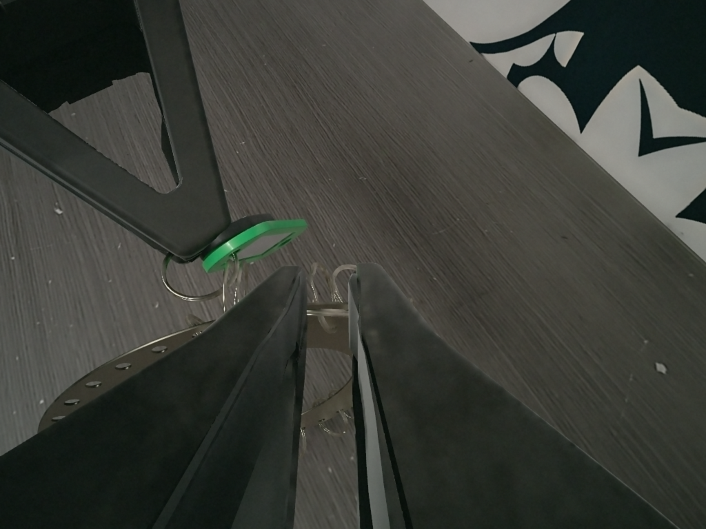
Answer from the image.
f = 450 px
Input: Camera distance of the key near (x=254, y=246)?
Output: ~5.1 in.
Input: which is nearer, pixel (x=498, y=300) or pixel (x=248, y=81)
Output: Pixel (x=498, y=300).
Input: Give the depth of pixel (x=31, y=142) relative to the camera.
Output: ~3.8 in.
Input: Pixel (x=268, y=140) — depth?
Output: ~16.1 in.
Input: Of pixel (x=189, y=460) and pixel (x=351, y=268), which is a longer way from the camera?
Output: Pixel (x=351, y=268).
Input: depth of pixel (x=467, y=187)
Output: ~15.5 in.
